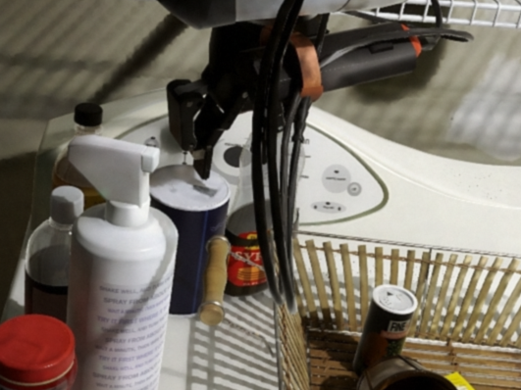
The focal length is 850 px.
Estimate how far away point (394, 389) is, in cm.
76.2
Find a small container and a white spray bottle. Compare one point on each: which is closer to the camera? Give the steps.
Small container: pixel (391, 317), depth ≈ 76.8 cm
White spray bottle: pixel (134, 286), depth ≈ 63.6 cm
Compare the depths: 63.6 < 76.8
Closer to the camera: white spray bottle
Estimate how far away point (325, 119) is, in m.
1.023
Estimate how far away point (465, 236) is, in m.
1.004
